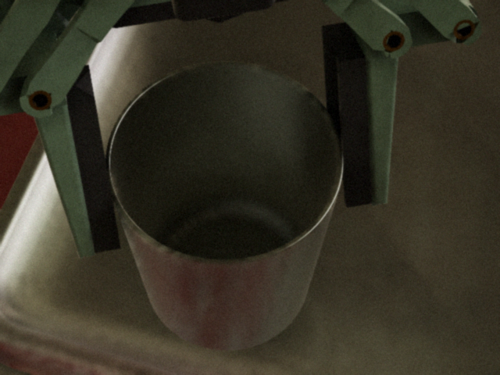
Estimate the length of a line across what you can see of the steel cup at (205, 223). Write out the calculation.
Physical size ≈ 8.9 cm
Endpoints: (172, 331), (255, 64)
Size in pixels = √((255 − 172)² + (331 − 64)²) = 280 px
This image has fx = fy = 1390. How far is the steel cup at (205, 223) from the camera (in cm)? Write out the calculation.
Distance = focal length × physical size / size in pixels = 1390 × 8.9 / 280 = 44.2 cm
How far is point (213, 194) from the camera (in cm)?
46.5
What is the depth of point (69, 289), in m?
0.503
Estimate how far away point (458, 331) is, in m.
0.491
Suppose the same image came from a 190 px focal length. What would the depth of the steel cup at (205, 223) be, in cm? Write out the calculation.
Distance = focal length × physical size / size in pixels = 190 × 8.9 / 280 = 6.0 cm
